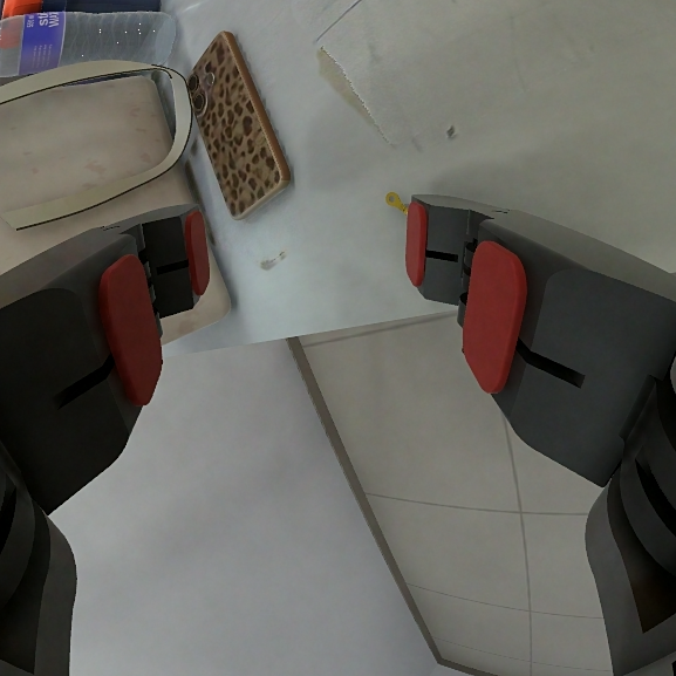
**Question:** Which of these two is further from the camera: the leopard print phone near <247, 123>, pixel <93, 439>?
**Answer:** the leopard print phone near <247, 123>

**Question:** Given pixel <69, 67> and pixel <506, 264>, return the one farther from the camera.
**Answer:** pixel <69, 67>

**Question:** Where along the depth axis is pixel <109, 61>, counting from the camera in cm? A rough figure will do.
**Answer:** 19 centimeters

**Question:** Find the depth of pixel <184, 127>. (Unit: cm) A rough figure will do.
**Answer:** 24 centimeters

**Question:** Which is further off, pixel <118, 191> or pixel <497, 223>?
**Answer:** pixel <118, 191>

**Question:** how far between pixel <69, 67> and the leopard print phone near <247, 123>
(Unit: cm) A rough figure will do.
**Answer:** 18 centimeters

